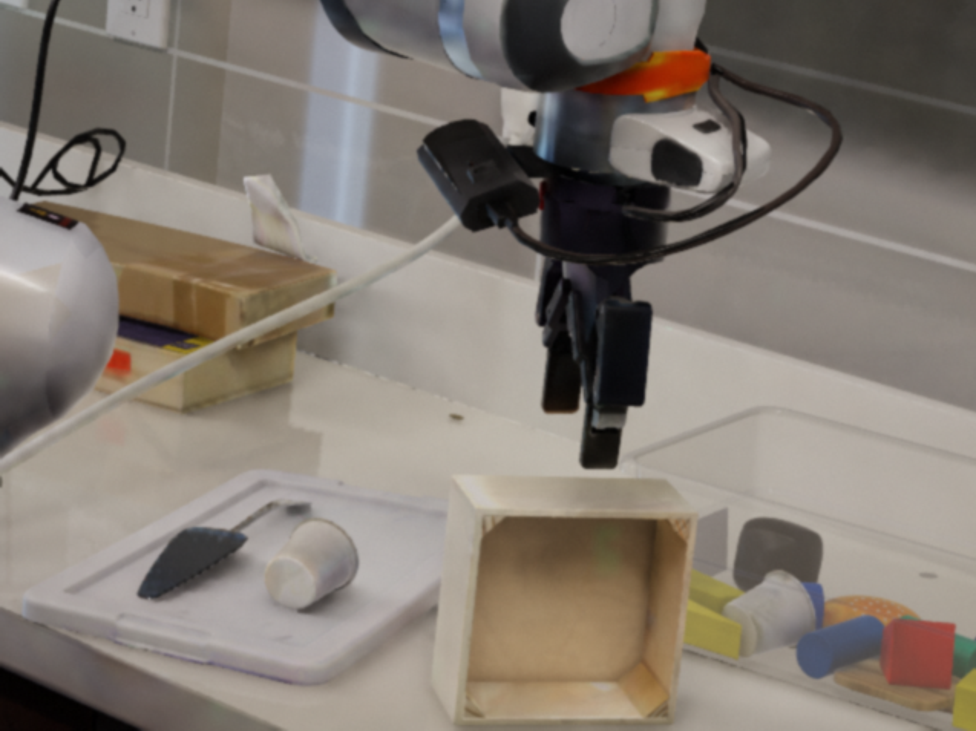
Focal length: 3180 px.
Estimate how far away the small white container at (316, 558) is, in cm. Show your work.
Actual size ≈ 6.0 cm
Edge pixels: (265, 584), (351, 539)
Size in pixels = √((351 − 265)² + (584 − 539)²) = 97 px
Depth = focal length × actual size / size in pixels = 3180 × 6.0 / 97 = 196.7 cm
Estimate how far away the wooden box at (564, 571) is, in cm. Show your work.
Actual size ≈ 14.3 cm
Edge pixels: (561, 724), (567, 476)
Size in pixels = √((567 − 561)² + (724 − 476)²) = 248 px
Depth = focal length × actual size / size in pixels = 3180 × 14.3 / 248 = 183.4 cm
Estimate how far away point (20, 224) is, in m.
1.447
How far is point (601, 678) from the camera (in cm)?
190.4
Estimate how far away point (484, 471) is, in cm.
231.2
